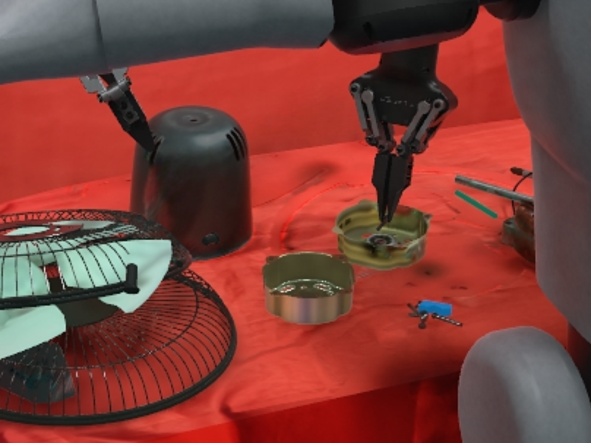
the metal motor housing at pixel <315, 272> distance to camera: 2.49m
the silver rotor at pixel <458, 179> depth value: 2.54m
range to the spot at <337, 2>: 1.81m
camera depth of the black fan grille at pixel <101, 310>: 2.37m
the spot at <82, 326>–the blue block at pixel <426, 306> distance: 0.30m
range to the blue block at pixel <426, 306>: 2.44m
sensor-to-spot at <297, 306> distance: 2.42m
